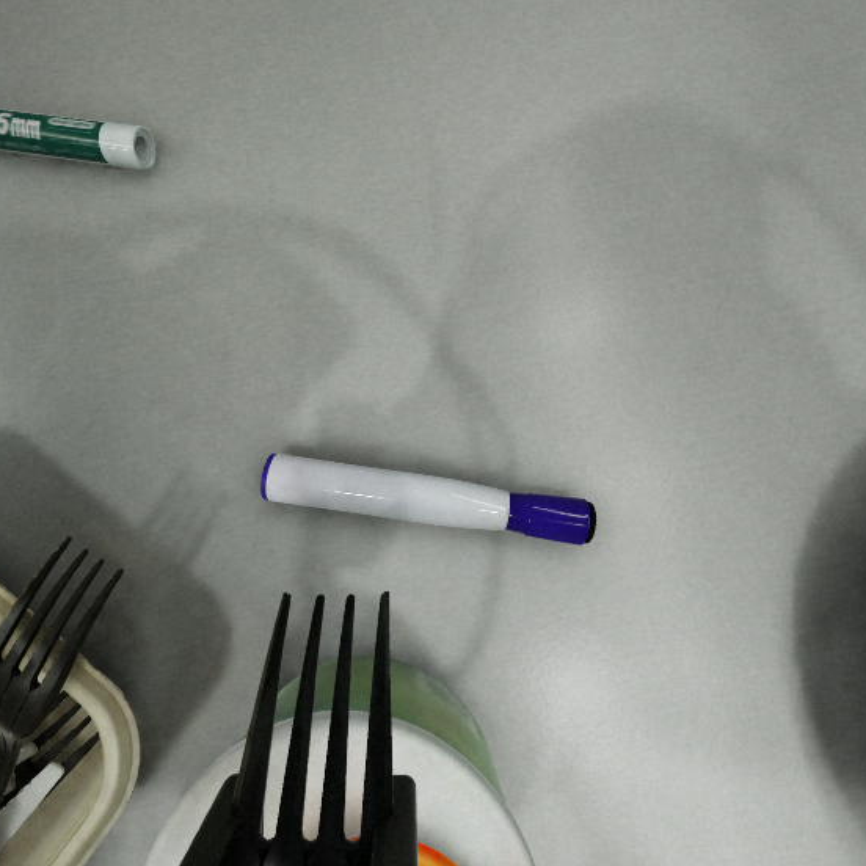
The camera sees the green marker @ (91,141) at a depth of 22.1 centimetres.
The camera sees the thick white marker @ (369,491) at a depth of 18.8 centimetres.
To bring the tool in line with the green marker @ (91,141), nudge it left.
